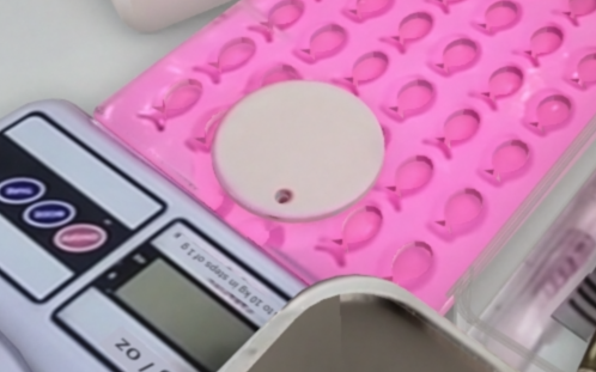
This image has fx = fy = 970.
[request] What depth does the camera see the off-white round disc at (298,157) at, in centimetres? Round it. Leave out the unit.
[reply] 36
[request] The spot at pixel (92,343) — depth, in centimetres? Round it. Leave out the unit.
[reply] 31
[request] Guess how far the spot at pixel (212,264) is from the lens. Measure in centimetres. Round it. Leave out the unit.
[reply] 33
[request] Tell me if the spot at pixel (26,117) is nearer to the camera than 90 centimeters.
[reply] yes
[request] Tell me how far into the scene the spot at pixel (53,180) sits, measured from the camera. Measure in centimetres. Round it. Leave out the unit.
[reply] 35
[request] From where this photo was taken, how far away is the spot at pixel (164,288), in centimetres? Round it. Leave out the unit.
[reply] 33
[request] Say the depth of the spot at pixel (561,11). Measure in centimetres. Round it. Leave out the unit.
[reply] 40
